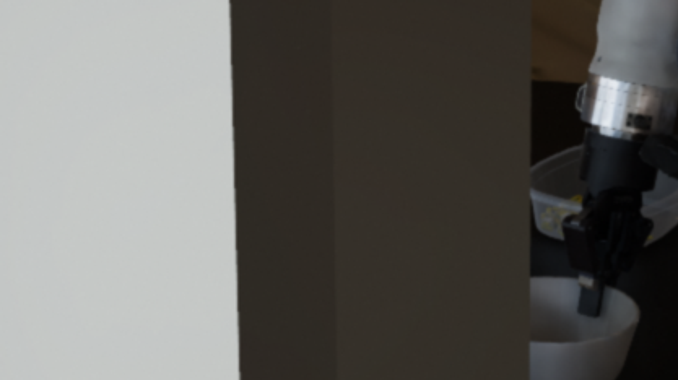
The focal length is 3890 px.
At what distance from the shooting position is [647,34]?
11.833ft

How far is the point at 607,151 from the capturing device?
3.633 metres

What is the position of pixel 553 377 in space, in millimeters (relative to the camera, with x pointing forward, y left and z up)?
(3575, -197, -173)

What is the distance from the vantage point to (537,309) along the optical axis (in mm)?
3701

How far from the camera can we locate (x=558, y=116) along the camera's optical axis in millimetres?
4359

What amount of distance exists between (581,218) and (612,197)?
0.041 m

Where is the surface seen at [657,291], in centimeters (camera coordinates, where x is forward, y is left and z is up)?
(390.1, -32.0, -10.2)

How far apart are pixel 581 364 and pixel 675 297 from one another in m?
0.339

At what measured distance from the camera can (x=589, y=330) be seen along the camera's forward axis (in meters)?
3.691

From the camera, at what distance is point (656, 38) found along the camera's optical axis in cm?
360.8

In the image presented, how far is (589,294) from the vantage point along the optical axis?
3.676m

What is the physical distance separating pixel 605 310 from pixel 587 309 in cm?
1.7

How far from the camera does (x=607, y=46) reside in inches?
142.87

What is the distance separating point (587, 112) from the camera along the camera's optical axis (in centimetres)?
364.1

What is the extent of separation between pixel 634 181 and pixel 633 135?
0.043 meters

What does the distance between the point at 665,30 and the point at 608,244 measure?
211mm

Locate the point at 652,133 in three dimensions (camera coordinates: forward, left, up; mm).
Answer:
(3625, -292, 52)

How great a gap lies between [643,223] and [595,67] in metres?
0.168
